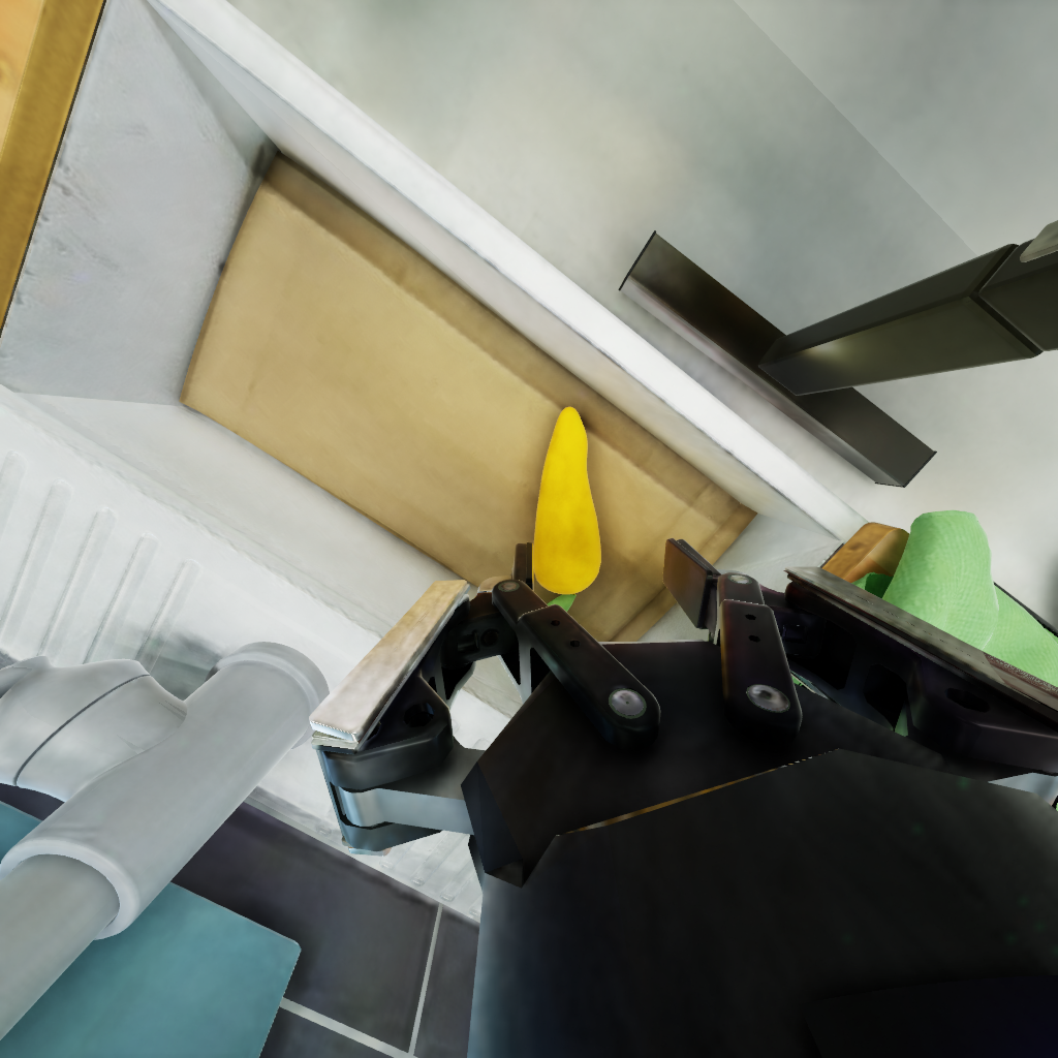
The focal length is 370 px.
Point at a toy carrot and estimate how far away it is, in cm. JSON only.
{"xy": [564, 480], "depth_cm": 19.8}
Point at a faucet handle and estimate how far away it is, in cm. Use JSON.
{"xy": [43, 692], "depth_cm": 10.6}
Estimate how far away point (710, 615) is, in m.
0.127
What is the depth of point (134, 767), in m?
0.106
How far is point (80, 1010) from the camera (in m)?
0.097
